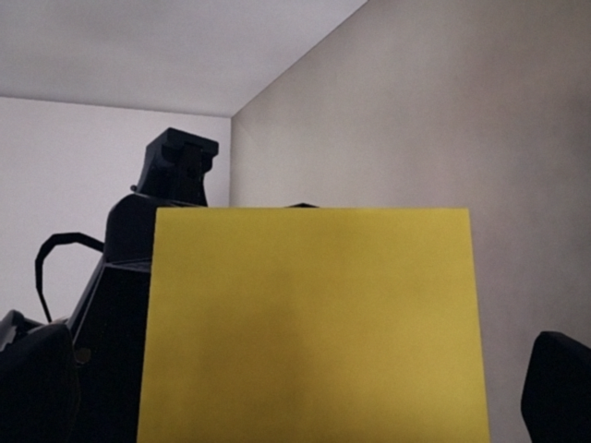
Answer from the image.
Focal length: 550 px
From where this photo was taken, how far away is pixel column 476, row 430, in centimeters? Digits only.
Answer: 9.4
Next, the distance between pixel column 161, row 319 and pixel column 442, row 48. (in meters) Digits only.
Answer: 0.312
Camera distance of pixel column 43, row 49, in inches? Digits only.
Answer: 23.5
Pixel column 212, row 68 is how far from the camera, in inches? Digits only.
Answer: 25.7
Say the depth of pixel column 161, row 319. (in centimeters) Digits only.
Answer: 10.0
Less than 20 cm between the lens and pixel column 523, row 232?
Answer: No.
